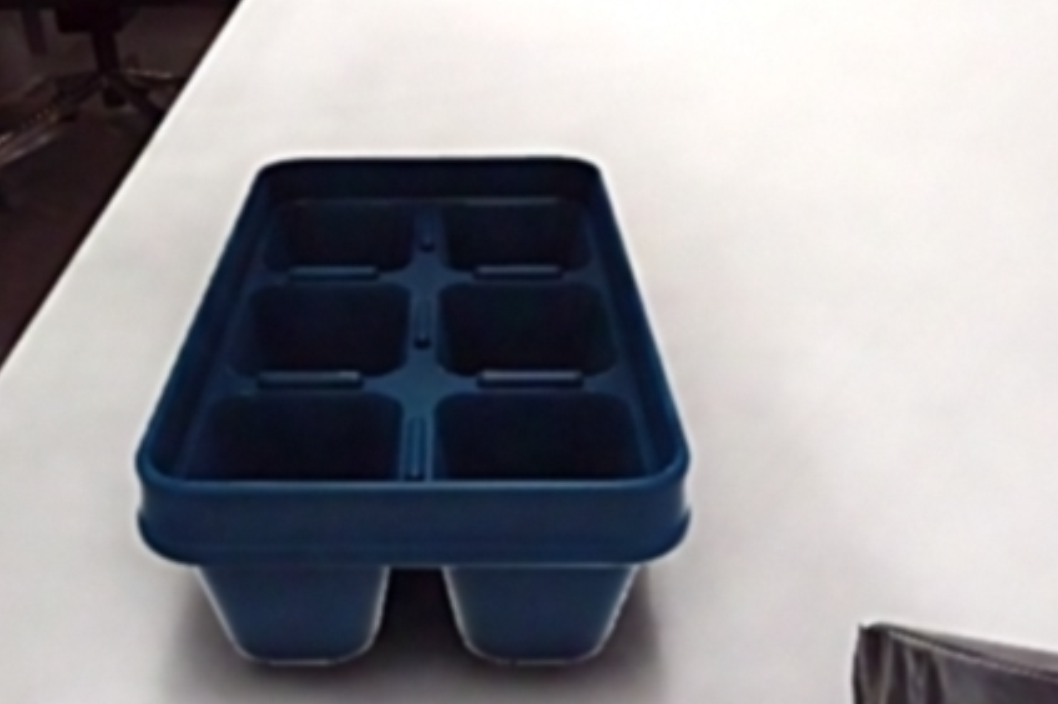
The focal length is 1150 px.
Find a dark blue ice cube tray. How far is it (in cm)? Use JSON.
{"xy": [477, 288], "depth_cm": 18.7}
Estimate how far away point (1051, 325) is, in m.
0.227
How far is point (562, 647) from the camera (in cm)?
14.4
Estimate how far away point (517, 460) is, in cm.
16.0
